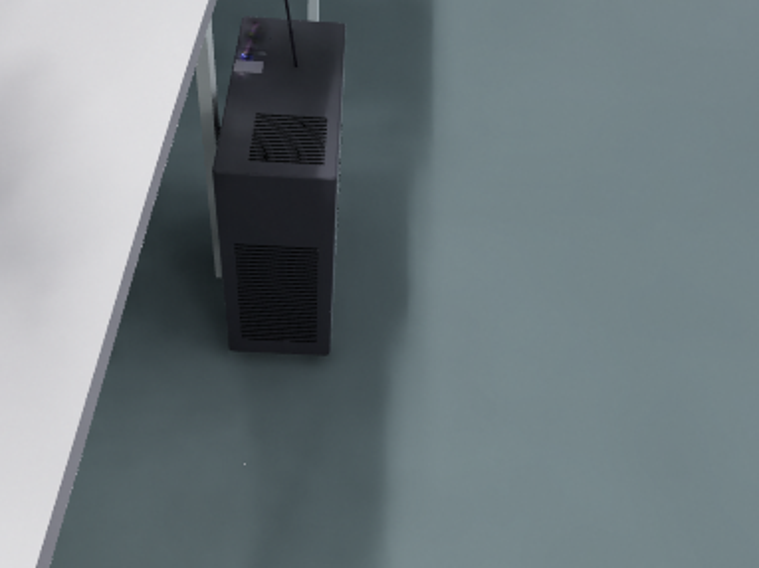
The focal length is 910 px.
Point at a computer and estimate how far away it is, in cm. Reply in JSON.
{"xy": [270, 105], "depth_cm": 141.3}
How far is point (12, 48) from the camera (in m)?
0.898
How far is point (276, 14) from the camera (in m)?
2.359
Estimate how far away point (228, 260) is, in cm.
143.8
